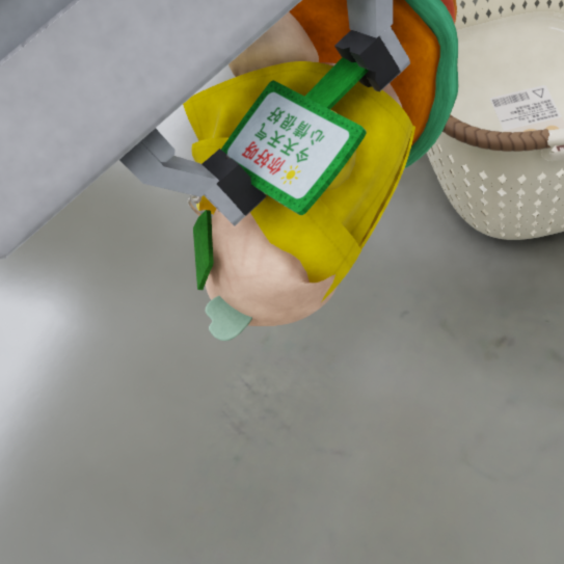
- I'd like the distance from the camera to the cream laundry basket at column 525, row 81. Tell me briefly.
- About 62.9cm.
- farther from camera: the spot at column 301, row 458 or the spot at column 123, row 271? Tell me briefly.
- The more distant is the spot at column 123, row 271.
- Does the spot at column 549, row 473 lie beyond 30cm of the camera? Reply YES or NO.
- YES
